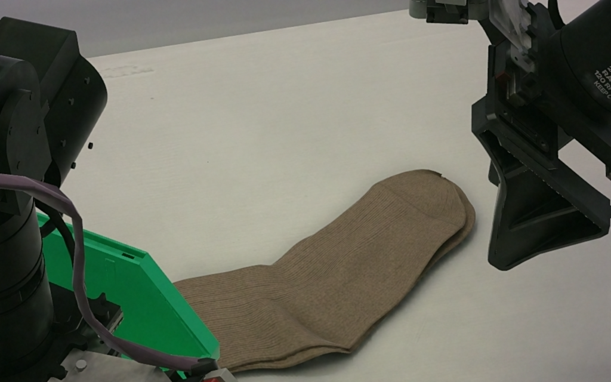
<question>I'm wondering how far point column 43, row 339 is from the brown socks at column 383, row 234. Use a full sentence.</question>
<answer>The distance of the brown socks at column 383, row 234 from point column 43, row 339 is about 0.46 meters.</answer>
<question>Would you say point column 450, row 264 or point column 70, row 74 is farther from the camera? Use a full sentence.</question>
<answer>Ranking point column 450, row 264 and point column 70, row 74 by depth, the farther comes out as point column 450, row 264.</answer>
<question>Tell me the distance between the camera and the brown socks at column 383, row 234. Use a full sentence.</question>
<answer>The picture puts the brown socks at column 383, row 234 at a depth of 1.55 meters.</answer>
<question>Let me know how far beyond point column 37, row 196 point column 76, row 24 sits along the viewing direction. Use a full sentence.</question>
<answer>From the viewpoint, point column 76, row 24 is farther than point column 37, row 196 by approximately 0.79 meters.</answer>
